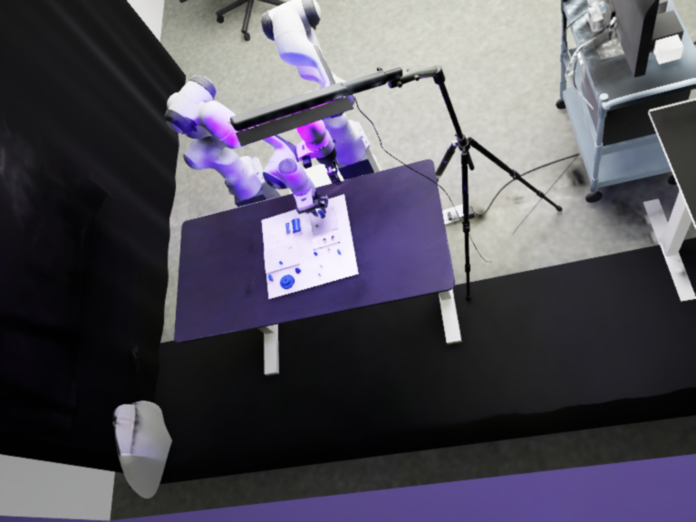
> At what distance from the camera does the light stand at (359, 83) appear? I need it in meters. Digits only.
1.79
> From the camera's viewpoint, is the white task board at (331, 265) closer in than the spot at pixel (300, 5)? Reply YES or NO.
NO.
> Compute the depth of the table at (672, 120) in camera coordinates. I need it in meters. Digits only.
2.20
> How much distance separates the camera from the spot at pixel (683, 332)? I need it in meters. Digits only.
2.49
